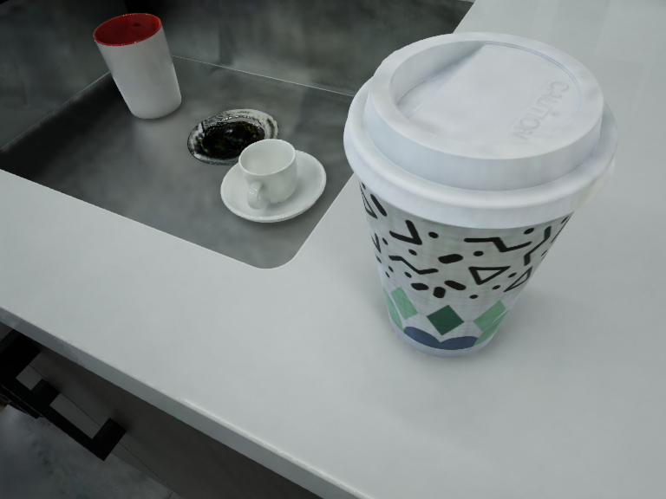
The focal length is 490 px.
Please tell me the depth of the white plastic cup lid @ x=460, y=161 as seen from the camera. Measure in cm.

approx. 14 cm

What margin of depth does the white mug @ x=138, y=57 have over the patterned paper cup @ x=460, y=293 (cm)?

approx. 44 cm

From this vantage point, how far off is point x=307, y=359 (cm)?

approx. 25 cm

Does the white teacup @ x=264, y=166 lie beyond 20 cm of the camera? Yes or no?

yes

Does point x=466, y=448 fall at a range of less than 9 cm from the camera? Yes or no?

no

what is distance of point x=5, y=425 to the camera
Measure in cm.

approx. 115 cm

As seen in the photo, which lies farther from the camera: point x=556, y=116 or point x=55, y=362?

point x=55, y=362

Compared with point x=199, y=157, is point x=124, y=347 farther from the camera? Yes or no?

no

